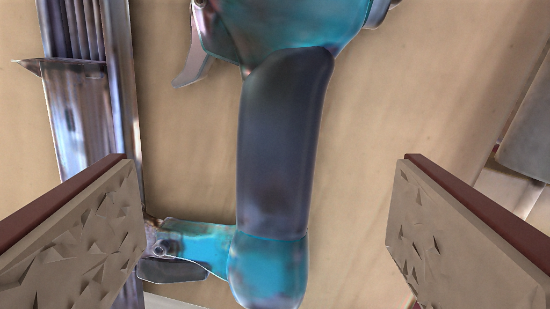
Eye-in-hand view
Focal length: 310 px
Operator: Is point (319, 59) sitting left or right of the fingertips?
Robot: From what I can see, right.
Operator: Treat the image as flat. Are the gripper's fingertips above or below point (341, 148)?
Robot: The gripper's fingertips appear below point (341, 148) in the image.
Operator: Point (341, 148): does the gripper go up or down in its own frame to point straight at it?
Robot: You'd move down.
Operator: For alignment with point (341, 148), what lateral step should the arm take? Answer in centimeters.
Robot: It comes to 4.0cm right.
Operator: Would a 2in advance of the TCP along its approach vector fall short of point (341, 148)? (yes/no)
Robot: Yes.
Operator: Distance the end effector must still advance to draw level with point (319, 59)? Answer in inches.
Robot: 2.4in in the pointing direction.
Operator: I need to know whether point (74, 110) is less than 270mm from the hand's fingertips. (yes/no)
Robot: Yes.
